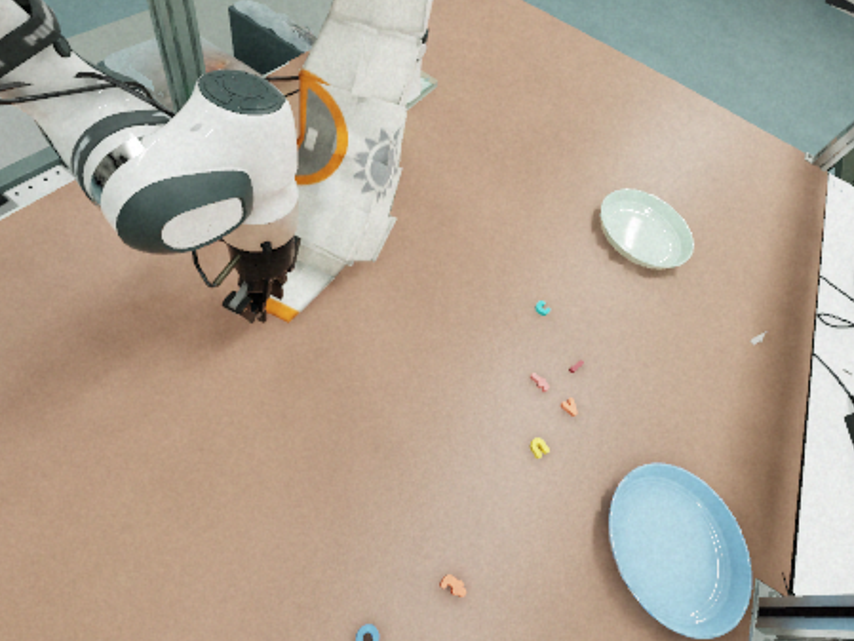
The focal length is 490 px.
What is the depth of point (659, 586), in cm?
62.7
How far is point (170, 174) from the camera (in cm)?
38.8
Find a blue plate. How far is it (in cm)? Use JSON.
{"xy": [676, 529], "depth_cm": 67.2}
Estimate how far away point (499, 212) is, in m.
0.949
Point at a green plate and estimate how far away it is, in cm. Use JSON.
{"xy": [645, 233], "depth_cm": 100.5}
